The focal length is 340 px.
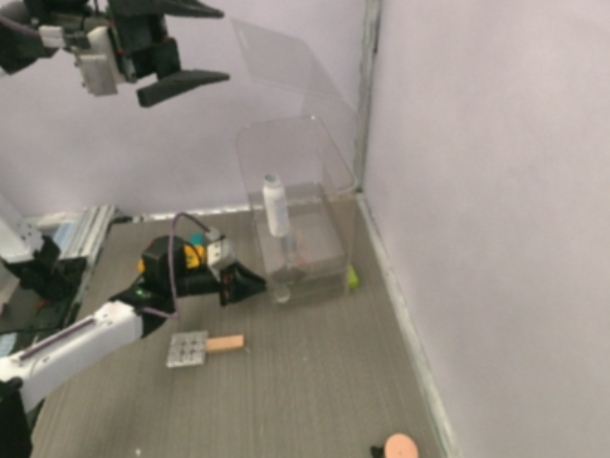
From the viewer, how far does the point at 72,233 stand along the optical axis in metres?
0.95

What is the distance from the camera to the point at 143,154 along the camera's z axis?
36.96 inches

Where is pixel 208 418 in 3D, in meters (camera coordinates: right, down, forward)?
(-0.172, 0.341, 0.603)

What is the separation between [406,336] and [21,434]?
63.4 centimetres

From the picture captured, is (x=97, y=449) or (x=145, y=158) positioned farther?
(x=145, y=158)

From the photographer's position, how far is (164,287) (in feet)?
1.98

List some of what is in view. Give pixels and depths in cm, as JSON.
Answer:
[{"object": "clear plastic organizer", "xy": [321, 251], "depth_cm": 61.7}]

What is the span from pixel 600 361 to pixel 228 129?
0.87 meters

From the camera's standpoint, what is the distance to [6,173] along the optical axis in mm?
934

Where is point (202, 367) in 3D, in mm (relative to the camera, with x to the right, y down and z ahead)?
(-201, 276, 670)

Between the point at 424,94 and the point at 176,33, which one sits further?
the point at 176,33

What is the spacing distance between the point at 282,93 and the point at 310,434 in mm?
756

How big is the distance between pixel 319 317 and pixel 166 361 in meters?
0.32

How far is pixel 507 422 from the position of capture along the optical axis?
0.42m

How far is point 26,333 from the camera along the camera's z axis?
74.2cm

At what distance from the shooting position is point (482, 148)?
416 millimetres

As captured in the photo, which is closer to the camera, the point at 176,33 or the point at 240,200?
the point at 176,33

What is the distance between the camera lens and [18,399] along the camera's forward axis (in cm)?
39.3
